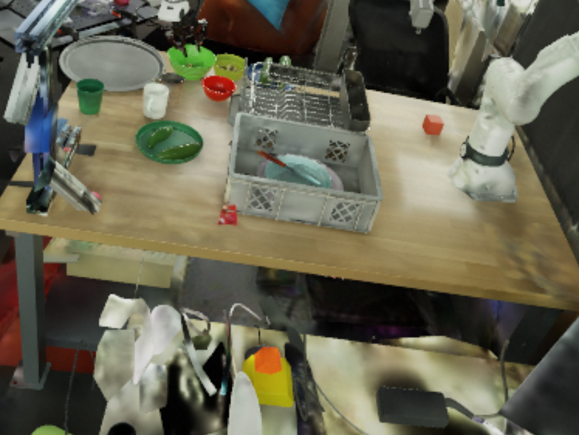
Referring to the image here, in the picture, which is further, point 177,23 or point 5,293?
point 5,293

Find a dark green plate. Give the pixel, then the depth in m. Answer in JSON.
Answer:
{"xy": [185, 130], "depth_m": 1.771}

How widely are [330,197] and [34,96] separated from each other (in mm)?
708

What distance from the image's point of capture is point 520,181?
194.9 cm

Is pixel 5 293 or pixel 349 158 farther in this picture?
pixel 5 293

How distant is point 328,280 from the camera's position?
2282 millimetres

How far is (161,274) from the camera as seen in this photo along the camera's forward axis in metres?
2.102

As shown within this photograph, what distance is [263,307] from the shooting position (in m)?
1.444

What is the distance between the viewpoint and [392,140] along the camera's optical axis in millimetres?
1976

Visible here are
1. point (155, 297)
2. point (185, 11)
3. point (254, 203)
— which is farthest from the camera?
point (155, 297)

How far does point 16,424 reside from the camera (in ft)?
6.131

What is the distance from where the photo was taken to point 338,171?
5.830 ft

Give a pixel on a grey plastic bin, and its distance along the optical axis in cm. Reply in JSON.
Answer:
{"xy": [293, 140], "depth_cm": 174.1}

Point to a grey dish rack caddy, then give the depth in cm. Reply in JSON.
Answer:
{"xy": [349, 110], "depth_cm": 175.9}

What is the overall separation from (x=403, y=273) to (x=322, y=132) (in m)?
0.462

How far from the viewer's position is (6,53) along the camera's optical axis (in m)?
3.245

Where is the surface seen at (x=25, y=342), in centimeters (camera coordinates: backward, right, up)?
(-183.0, -74.9, -34.7)

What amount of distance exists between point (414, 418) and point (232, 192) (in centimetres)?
66.1

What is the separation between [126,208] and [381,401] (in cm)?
74.0

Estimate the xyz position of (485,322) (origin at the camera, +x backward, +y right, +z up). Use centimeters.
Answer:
(-235.8, 74.2, -39.0)
